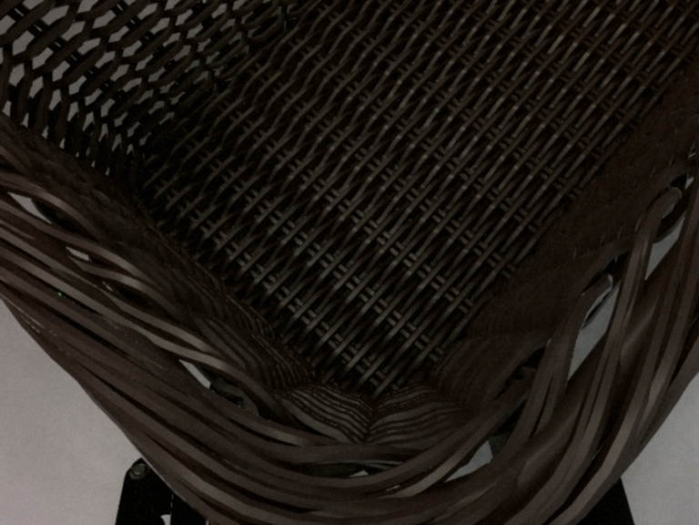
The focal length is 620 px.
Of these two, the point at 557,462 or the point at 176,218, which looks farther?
the point at 176,218

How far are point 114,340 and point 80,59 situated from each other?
4.73 inches

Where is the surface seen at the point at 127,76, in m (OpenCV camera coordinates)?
(-0.070, -0.058, 0.196)

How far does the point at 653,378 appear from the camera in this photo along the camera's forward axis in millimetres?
88

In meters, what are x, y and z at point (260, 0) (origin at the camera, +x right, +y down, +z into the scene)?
(-0.031, -0.091, 0.217)

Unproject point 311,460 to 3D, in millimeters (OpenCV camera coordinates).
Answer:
(-6, 29, 92)

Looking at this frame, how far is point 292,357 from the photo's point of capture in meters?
0.165

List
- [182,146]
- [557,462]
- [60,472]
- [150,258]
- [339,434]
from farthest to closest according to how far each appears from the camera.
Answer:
[182,146], [60,472], [150,258], [339,434], [557,462]

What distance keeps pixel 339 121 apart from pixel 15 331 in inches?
5.10

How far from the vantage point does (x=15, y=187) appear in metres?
0.112

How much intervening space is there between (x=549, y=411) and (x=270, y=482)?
0.042 metres

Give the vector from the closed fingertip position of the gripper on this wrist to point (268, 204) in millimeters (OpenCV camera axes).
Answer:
(-33, -58, 56)

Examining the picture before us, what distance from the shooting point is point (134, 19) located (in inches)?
7.44

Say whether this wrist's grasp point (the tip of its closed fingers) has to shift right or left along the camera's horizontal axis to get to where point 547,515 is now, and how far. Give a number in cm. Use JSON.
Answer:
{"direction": "right", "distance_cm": 2.1}

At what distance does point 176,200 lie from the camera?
8.25 inches

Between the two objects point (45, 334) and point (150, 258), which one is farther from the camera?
point (150, 258)

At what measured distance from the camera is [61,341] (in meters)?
0.096

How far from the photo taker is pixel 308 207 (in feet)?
0.691

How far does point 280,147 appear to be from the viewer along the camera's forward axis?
216 millimetres

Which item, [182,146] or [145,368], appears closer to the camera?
[145,368]

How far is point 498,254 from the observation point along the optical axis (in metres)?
0.206

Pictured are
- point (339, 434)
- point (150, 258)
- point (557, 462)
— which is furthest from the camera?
point (150, 258)

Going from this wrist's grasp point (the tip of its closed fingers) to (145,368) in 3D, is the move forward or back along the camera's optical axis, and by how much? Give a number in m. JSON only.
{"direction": "back", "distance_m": 0.059}

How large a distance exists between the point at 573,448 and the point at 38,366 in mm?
175

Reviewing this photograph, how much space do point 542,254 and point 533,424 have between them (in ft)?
0.302

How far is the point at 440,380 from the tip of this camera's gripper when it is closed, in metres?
0.022

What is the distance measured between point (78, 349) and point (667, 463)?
0.175m
